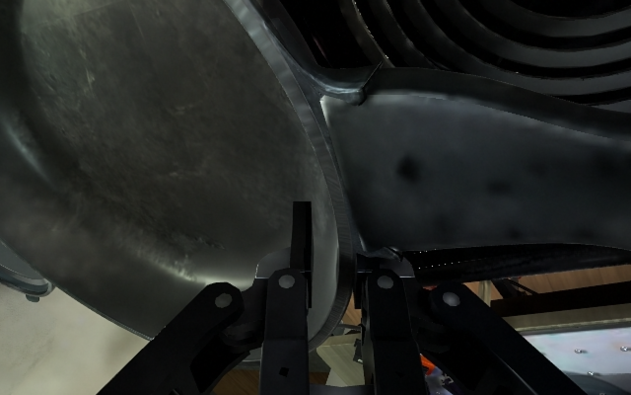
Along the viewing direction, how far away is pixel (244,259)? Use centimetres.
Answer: 25.3 centimetres
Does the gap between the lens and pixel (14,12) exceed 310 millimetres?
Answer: no
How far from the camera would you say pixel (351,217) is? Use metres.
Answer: 0.120 metres
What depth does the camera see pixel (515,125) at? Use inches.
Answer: 3.2 inches
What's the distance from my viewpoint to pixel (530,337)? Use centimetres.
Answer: 41.5 centimetres
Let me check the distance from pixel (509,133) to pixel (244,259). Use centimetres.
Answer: 20.1 centimetres
